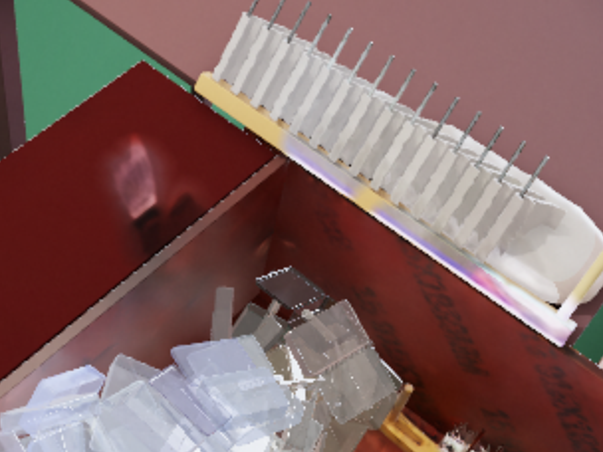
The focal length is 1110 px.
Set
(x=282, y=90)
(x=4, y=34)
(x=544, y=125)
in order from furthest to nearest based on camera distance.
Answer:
1. (x=4, y=34)
2. (x=544, y=125)
3. (x=282, y=90)

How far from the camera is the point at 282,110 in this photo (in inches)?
49.62

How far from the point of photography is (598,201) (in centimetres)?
128.8

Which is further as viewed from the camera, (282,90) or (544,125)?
(544,125)

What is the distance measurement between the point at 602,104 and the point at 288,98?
40.7 cm

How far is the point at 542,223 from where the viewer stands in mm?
1206

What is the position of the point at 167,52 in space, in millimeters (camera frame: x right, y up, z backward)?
(-159, 206, -1315)

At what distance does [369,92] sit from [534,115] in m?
0.250

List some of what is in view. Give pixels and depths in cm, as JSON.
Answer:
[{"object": "empty box", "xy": [135, 407], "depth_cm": 111.3}, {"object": "wooden rack", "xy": [421, 449], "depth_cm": 138.7}]

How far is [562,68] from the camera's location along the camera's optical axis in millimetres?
1399

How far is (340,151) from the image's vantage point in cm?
122.3

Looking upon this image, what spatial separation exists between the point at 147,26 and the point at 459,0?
0.405 meters

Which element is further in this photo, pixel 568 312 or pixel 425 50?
pixel 425 50

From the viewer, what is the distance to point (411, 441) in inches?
54.75

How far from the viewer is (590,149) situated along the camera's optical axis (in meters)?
1.330

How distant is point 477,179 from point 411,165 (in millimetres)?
71

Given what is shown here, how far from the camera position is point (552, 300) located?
3.884ft

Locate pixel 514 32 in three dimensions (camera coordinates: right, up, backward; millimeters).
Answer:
(271, 246, -1421)
